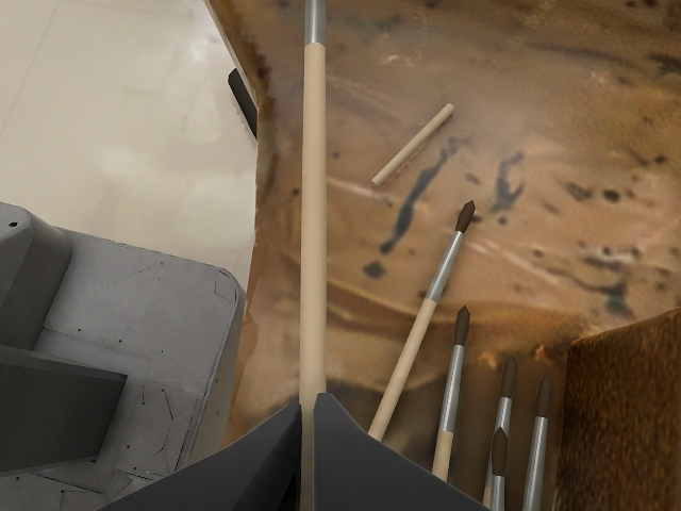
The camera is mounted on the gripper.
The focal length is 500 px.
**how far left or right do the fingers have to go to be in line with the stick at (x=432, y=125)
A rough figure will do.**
5 centimetres to the right

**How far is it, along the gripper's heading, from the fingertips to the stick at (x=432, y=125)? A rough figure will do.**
Approx. 16 centimetres

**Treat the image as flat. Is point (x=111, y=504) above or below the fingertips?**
Below

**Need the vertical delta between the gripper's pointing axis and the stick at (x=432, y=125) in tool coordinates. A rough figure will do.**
6 centimetres up

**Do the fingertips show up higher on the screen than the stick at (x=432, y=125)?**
No

